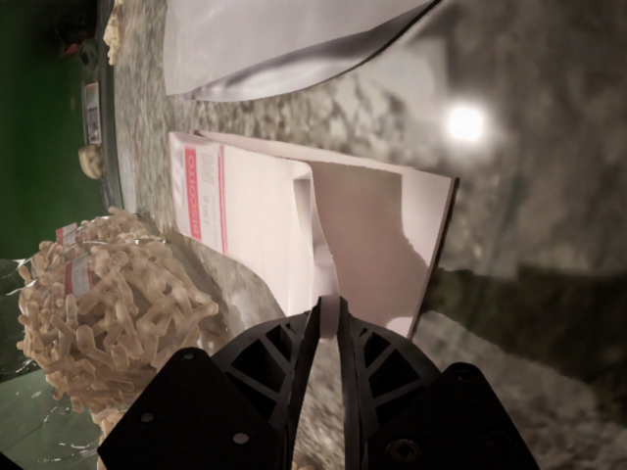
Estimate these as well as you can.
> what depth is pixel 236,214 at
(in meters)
It's about 0.227m away.
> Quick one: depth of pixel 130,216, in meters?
About 0.459m.
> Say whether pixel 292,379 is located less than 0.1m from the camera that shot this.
yes
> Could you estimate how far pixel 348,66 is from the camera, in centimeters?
The depth is 13.1cm.
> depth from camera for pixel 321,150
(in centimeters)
It's about 15.7cm away.
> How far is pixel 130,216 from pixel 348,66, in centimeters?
45.6cm
